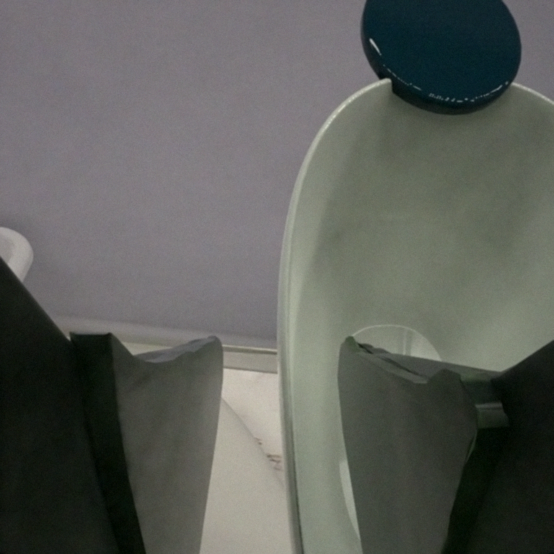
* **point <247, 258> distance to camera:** 47 centimetres
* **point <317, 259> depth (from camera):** 16 centimetres
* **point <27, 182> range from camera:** 45 centimetres
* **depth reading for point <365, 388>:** 10 centimetres
